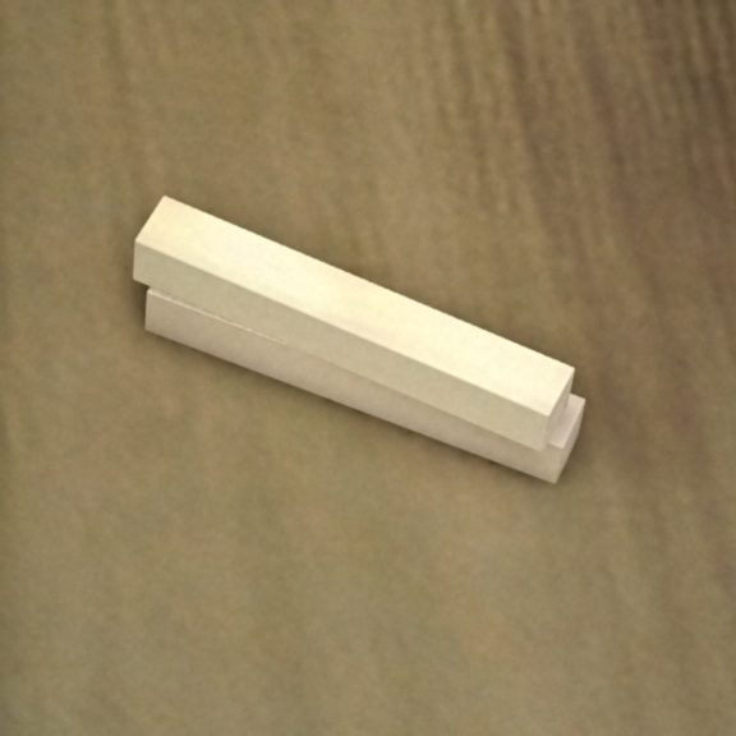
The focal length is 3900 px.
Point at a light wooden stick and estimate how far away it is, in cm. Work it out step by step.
Position in the image: (211, 260)
Edge pixels: (139, 232), (563, 412)
Apparent span = sqrt((563 - 139)^2 + (412 - 232)^2) = 461 px
Actual span: about 7.1 cm
Depth = focal length * actual span / apparent span = 3900 * 7.1 / 461 = 60.1 cm
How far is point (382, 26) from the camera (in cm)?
65.0
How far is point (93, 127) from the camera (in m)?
0.631
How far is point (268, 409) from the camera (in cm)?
60.2
